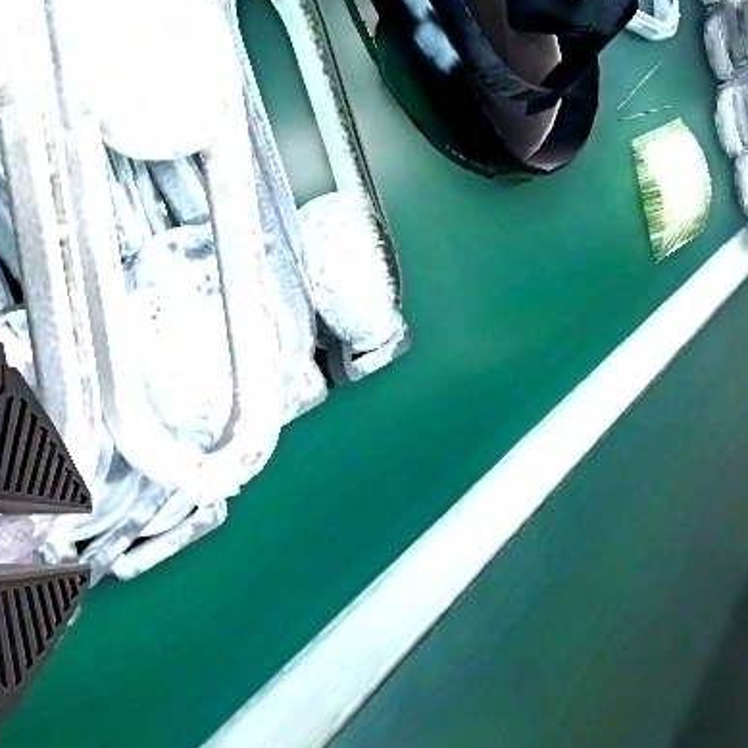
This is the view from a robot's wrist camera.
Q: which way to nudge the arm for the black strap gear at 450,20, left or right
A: right
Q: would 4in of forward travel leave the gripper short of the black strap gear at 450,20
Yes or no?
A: yes
